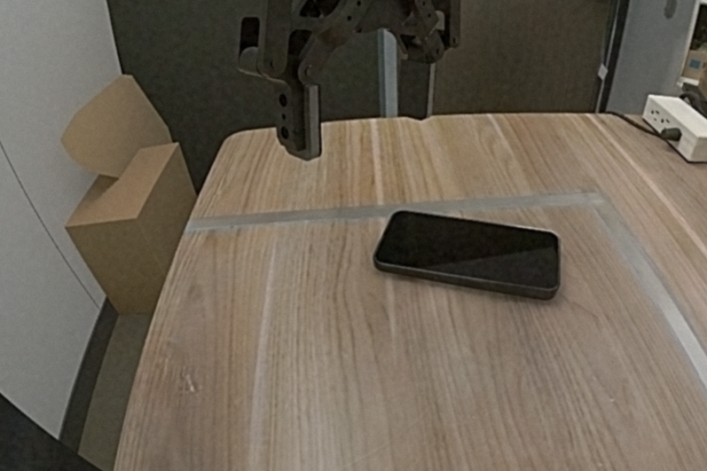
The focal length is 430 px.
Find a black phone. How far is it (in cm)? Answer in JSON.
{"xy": [405, 244], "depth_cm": 38.7}
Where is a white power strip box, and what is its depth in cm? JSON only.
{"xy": [705, 142], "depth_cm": 50.3}
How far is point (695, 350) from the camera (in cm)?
29.8
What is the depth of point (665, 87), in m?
1.426
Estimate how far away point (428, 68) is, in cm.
24.6
